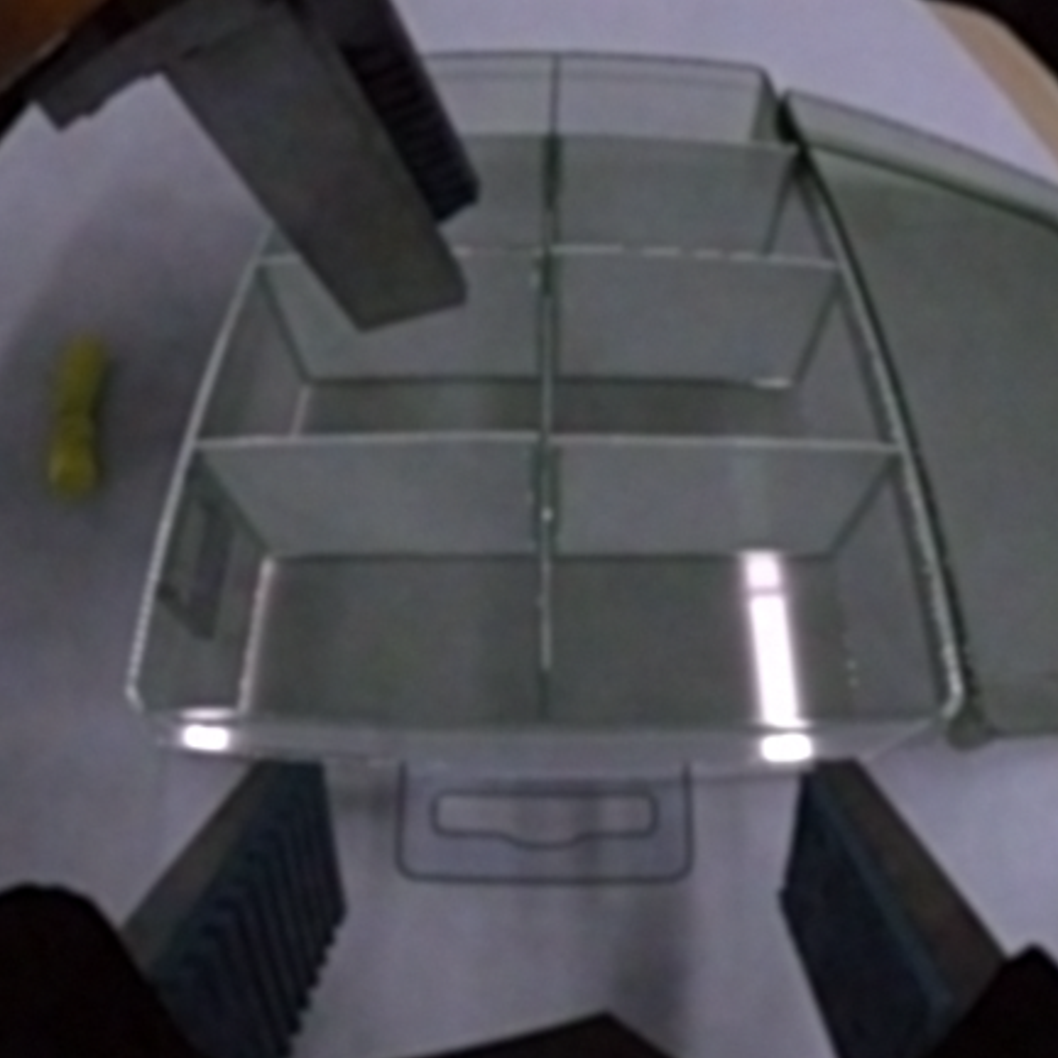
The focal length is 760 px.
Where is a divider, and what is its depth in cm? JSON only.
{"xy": [755, 488], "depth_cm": 13.6}
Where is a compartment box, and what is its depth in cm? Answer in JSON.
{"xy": [988, 579], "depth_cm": 13.4}
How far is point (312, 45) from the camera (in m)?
0.087
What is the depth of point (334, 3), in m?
0.110
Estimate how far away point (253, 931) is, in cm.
6.1
